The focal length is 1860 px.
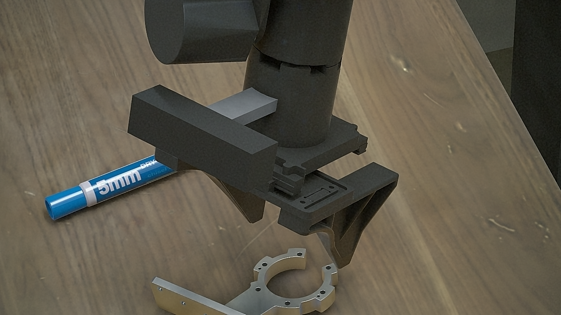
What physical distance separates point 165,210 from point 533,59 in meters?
0.821

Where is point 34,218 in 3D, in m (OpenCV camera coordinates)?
(-0.175, 0.044, 1.324)

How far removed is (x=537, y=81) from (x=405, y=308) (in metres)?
0.847

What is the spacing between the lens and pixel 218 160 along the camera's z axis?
1067 millimetres

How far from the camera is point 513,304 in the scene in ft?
4.092

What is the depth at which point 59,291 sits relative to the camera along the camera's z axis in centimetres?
127.4

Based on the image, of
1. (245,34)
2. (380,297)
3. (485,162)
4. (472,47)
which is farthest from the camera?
(472,47)

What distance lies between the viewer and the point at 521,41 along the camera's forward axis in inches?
81.53

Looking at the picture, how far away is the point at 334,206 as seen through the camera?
1.123 meters

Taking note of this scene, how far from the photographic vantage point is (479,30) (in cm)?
269.4

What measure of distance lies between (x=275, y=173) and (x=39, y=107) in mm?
344

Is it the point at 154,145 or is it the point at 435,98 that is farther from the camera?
the point at 435,98

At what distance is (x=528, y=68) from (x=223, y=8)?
41.30 inches

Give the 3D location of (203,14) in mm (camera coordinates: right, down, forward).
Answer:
(-44, -82, 1061)

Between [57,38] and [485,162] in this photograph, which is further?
[57,38]

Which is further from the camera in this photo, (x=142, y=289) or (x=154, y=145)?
(x=142, y=289)

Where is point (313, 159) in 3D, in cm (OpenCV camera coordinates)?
(2.0, 0.1, 112.9)

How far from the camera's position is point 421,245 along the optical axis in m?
1.289

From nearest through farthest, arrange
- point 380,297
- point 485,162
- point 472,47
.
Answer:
point 380,297 < point 485,162 < point 472,47

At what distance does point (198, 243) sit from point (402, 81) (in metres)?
0.219

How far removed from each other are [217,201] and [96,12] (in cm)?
23.6

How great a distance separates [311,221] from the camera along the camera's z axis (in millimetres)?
1107

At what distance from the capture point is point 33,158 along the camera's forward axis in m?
1.367
